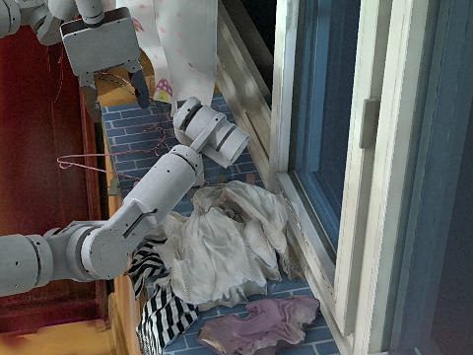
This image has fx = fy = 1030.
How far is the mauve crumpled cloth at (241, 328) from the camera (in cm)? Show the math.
Physical size ≈ 22.4 cm
Edges: (198, 333), (315, 321)
Apparent size = √((315 − 198)² + (333 − 321)²) = 118 px
Distance from the camera = focal length × physical size / apparent size = 1030 × 22.4 / 118 = 195.5 cm
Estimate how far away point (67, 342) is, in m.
3.057
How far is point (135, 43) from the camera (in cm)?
223.1
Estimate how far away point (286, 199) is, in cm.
216.0
